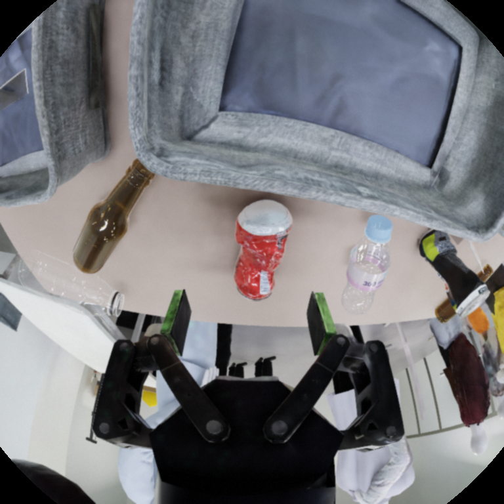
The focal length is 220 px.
end effector lateral offset to the red crushed can seen at (x=268, y=217) = right: 17 millimetres
the brown glass bottle seen at (x=93, y=237) sideways correction = left: 172 millimetres
the large clear plastic bottle seen at (x=76, y=289) distance from fingertips = 302 millimetres
